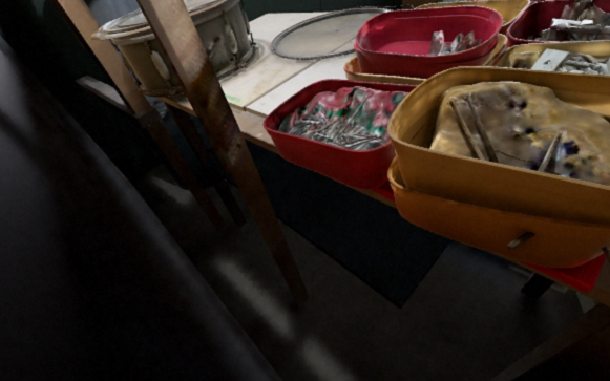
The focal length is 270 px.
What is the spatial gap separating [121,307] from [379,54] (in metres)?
0.442

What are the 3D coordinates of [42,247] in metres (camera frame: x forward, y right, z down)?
(0.157, -0.159, 0.034)

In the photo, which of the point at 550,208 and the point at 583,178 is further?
the point at 583,178

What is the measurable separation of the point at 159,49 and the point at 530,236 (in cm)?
82.4

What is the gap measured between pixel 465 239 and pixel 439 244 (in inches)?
18.29

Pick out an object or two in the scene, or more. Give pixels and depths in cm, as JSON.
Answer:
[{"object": "red bin", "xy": [356, 171], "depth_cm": 33.7}, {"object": "orange-yellow bin", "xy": [500, 225], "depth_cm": 23.6}]

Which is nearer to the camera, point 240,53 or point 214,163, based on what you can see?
point 240,53

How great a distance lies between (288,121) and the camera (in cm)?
44.4

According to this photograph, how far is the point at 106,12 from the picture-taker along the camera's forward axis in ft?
3.614

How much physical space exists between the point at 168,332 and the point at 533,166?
0.374 m

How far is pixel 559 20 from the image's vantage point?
1.383 feet

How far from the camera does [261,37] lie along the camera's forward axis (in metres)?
1.009

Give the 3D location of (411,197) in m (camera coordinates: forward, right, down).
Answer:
(0.272, 0.105, 0.007)

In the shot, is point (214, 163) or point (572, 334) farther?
point (214, 163)

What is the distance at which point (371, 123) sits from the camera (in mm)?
396

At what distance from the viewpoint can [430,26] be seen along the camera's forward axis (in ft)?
1.547

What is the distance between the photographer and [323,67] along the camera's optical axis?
0.689 metres

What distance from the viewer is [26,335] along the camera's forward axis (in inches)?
3.87
